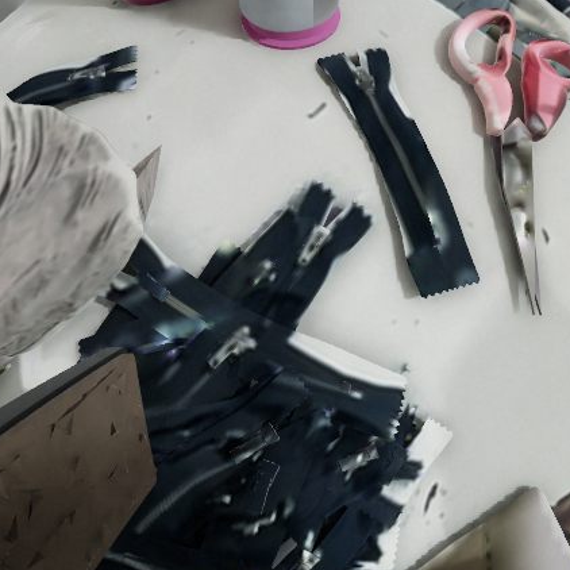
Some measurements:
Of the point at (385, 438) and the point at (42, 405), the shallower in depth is the point at (42, 405).
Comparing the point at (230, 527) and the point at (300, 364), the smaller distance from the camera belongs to the point at (230, 527).
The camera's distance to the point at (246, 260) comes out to 24.9 cm.
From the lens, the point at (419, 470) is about 22.3 cm away.
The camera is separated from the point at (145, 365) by 23.3 cm.
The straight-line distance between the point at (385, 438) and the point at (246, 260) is 10.7 cm.
